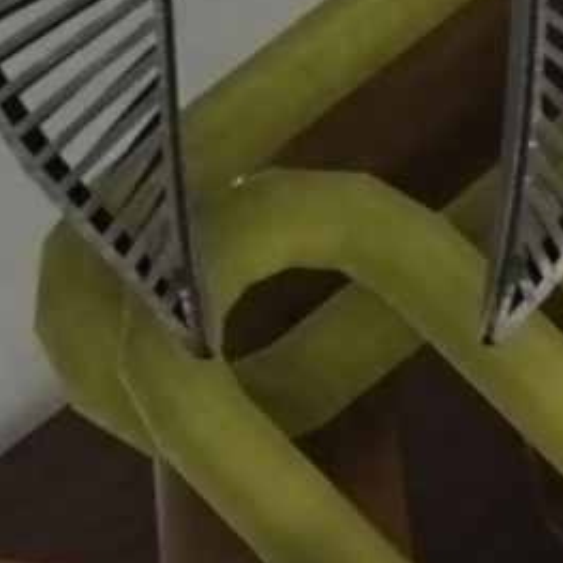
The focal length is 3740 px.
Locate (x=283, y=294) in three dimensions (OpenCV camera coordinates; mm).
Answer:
(0, 2, 504)

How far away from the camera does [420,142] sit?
51.7cm

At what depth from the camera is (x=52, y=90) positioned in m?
0.638

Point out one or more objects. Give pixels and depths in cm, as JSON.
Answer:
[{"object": "yellow u-shaped tube", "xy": [247, 448], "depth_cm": 43.7}]

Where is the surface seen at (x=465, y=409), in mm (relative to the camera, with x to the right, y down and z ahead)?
(29, 20, 597)

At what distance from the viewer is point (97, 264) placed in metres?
0.480

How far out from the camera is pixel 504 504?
0.589 metres

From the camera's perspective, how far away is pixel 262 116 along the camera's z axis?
0.490 meters

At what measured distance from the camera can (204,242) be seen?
450 mm

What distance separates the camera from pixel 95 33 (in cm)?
39.4

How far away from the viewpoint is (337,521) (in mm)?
433

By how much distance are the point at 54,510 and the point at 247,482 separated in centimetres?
15.7

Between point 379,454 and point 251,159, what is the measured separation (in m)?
0.044
